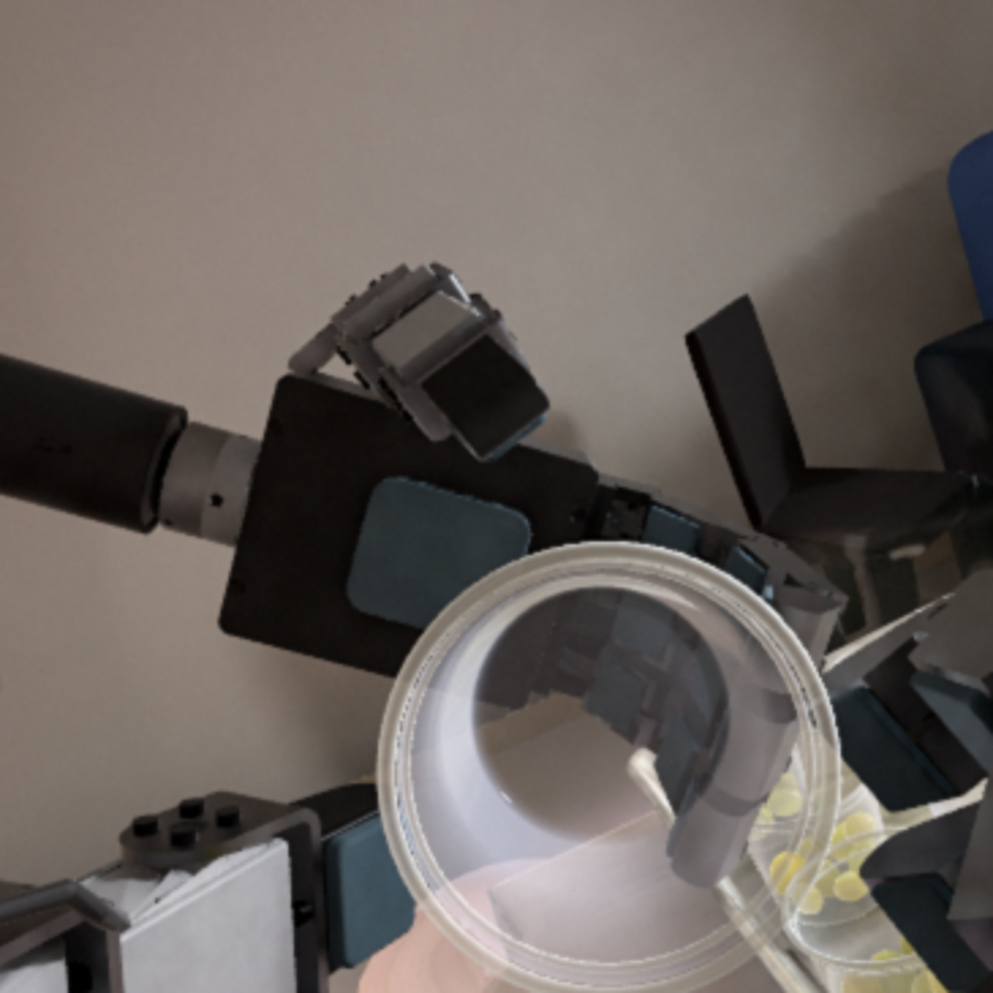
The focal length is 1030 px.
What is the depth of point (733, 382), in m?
1.983
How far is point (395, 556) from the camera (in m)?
0.378
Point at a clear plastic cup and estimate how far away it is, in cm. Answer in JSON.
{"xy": [567, 711], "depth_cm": 22.7}
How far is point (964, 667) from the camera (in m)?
0.124
